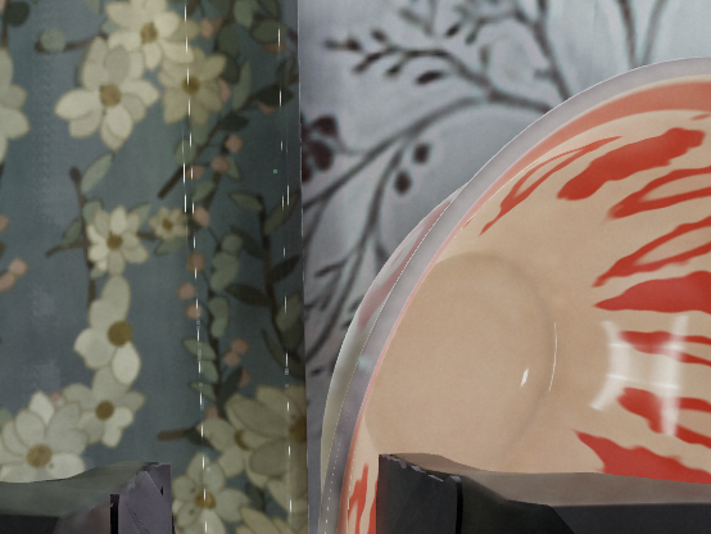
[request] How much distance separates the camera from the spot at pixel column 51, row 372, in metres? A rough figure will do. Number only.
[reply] 0.17
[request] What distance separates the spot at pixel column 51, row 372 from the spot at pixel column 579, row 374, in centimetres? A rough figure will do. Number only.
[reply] 11
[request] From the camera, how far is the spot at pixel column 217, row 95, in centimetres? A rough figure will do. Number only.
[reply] 17
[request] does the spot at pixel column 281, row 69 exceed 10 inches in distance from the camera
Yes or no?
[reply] No
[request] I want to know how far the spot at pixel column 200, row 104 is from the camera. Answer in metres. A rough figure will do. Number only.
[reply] 0.17
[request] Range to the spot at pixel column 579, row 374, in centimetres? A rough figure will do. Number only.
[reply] 22
